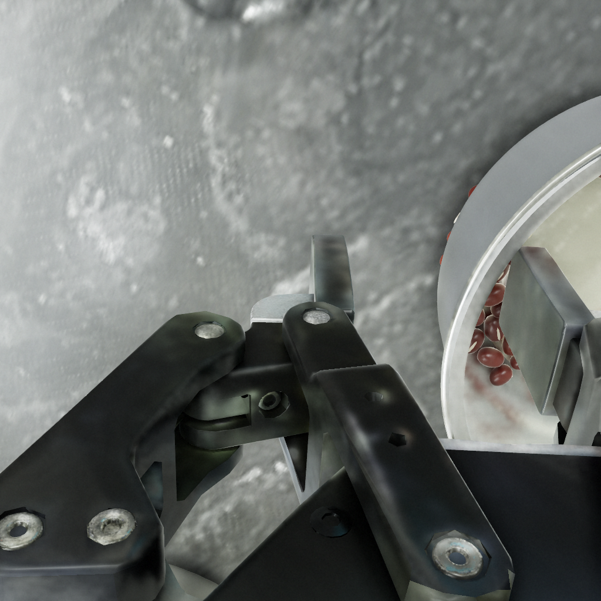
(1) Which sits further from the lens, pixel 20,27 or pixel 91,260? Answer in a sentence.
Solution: That's pixel 91,260.
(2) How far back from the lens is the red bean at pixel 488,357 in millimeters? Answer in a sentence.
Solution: The depth is 217 millimeters.
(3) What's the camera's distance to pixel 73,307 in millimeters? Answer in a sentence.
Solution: It's roughly 222 millimeters from the lens.
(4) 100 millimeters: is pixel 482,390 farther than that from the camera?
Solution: Yep
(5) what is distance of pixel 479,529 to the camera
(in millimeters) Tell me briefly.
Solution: Roughly 78 millimeters.
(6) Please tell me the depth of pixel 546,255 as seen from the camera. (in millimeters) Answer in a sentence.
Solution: That's 161 millimeters.
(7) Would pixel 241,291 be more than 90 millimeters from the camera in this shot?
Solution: Yep
